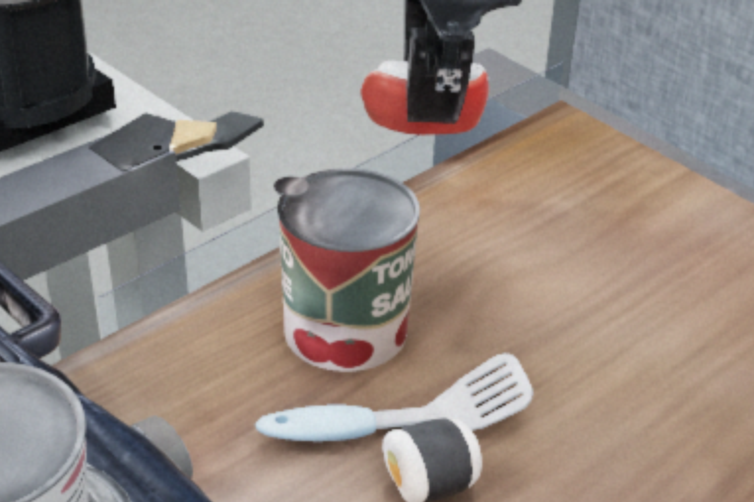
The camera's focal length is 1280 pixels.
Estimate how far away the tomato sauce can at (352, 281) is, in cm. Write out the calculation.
Physical size ≈ 9.4 cm
Endpoints: (344, 167), (359, 369)
Size in pixels = √((359 - 344)² + (369 - 167)²) = 203 px
Depth = focal length × physical size / size in pixels = 1280 × 9.4 / 203 = 59.3 cm
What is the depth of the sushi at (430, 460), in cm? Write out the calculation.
Physical size ≈ 3.8 cm
Endpoints: (390, 473), (478, 446)
Size in pixels = √((478 - 390)² + (473 - 446)²) = 92 px
Depth = focal length × physical size / size in pixels = 1280 × 3.8 / 92 = 52.9 cm
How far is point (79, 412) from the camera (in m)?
0.418
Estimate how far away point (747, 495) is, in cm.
55.2
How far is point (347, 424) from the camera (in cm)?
55.6
